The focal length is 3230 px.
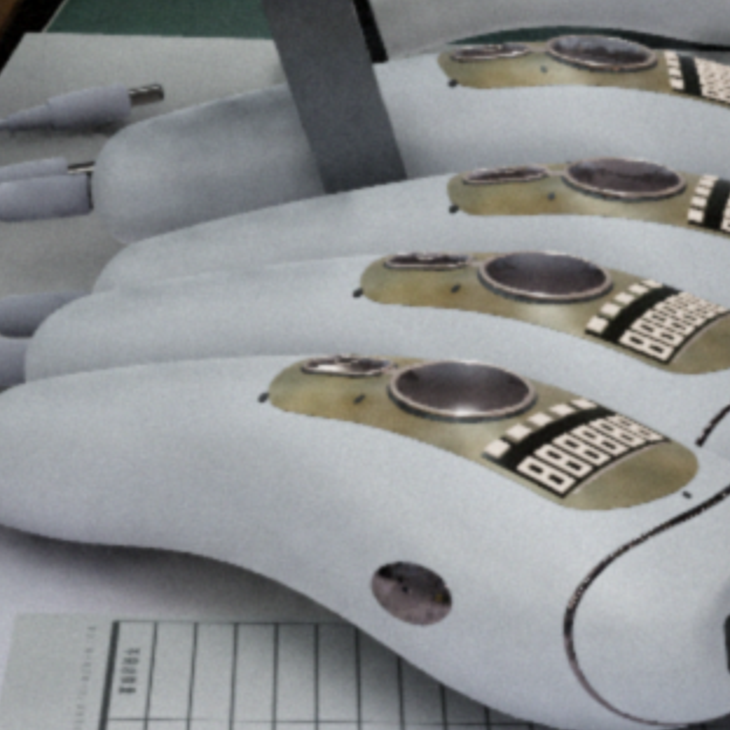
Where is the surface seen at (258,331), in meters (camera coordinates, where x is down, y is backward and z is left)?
(-0.007, -0.690, 0.023)

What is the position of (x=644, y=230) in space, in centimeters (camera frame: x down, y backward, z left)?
(-3.0, -71.9, -6.2)

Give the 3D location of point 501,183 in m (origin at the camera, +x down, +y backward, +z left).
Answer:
(-0.041, -0.740, -0.031)

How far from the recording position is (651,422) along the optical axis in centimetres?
64.0

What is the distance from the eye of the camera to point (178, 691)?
0.618 meters

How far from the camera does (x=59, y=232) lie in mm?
874

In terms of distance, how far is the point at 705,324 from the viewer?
666mm

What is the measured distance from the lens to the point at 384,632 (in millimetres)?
595

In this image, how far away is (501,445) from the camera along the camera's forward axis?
59.1 centimetres

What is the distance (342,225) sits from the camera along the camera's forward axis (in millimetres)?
743

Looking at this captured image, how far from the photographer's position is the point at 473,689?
0.587m

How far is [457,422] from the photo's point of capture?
59.8 centimetres
